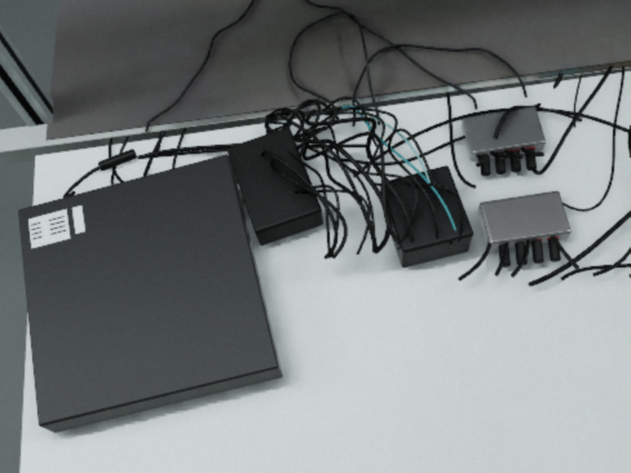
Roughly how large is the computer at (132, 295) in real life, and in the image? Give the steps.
Real size ≈ 30.3 cm
Opposite edges: (28, 321), (257, 265)
Size in pixels = √((257 − 28)² + (321 − 265)²) = 236 px
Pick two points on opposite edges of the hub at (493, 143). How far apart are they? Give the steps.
Real size ≈ 9.9 cm
Opposite edges: (466, 148), (544, 136)
Size in pixels = √((544 − 466)² + (148 − 136)²) = 79 px
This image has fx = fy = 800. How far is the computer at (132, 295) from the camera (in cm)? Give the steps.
Distance = focal length × real size ÷ size in pixels = 800 × 30.3 ÷ 236 = 102.7 cm
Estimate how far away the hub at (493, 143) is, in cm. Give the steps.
Distance = focal length × real size ÷ size in pixels = 800 × 9.9 ÷ 79 = 100.3 cm
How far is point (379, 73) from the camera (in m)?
1.15
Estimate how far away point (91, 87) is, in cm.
123.4
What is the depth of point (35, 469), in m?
1.01
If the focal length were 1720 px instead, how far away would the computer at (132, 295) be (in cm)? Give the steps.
Distance = focal length × real size ÷ size in pixels = 1720 × 30.3 ÷ 236 = 220.8 cm
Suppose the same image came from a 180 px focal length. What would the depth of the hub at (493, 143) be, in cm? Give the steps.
Distance = focal length × real size ÷ size in pixels = 180 × 9.9 ÷ 79 = 22.6 cm
